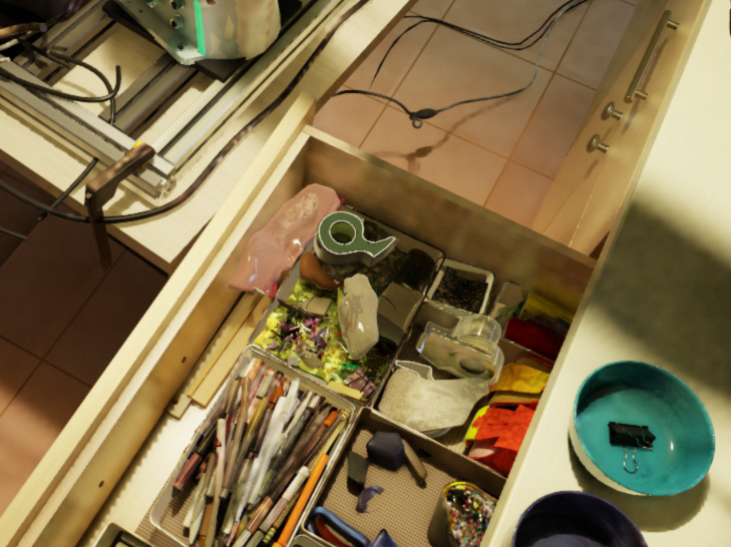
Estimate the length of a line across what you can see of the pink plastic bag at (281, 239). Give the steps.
Real size ≈ 5.3 cm
Opposite edges: (264, 226), (300, 253)
Size in pixels = √((300 - 264)² + (253 - 226)²) = 45 px
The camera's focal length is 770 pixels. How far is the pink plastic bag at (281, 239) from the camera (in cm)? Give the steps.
Depth = focal length × real size / size in pixels = 770 × 5.3 / 45 = 90.7 cm
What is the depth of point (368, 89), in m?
2.060
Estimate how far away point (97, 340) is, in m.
1.704
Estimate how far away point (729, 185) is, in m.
0.803
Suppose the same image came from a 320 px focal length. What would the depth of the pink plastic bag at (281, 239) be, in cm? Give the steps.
Depth = focal length × real size / size in pixels = 320 × 5.3 / 45 = 37.7 cm
